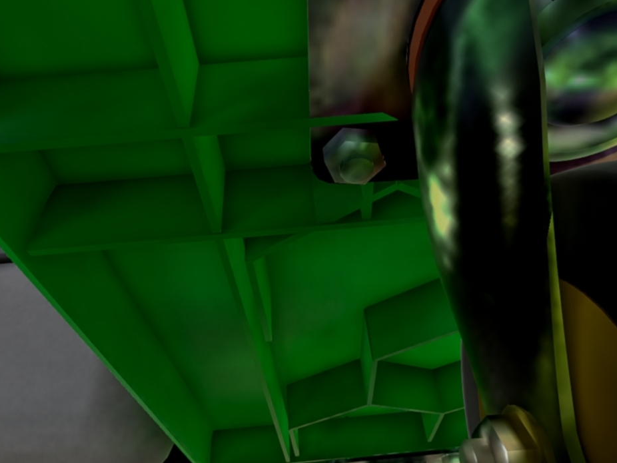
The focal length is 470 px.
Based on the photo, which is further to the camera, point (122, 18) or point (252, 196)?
point (252, 196)

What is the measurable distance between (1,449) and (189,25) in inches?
10.19

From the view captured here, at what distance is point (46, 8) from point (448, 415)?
32.2cm

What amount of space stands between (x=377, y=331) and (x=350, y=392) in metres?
0.06

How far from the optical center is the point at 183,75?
101 mm

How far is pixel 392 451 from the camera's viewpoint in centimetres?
31.0

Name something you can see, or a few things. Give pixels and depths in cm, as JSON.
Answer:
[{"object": "nut", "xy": [342, 140], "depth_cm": 10.3}]

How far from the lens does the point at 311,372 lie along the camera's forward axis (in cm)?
26.8

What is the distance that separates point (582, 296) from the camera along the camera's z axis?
0.06 m

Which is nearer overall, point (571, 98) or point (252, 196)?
point (571, 98)

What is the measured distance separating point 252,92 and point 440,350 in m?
0.20

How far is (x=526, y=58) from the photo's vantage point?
60 mm

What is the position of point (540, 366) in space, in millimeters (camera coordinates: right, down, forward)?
(34, 20, 68)

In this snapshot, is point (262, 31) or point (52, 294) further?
point (52, 294)

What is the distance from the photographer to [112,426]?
260mm

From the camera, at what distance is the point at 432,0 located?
0.08 metres

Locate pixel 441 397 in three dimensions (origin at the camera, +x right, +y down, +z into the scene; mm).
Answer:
(76, 95, 266)

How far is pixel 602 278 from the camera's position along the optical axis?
6.0cm
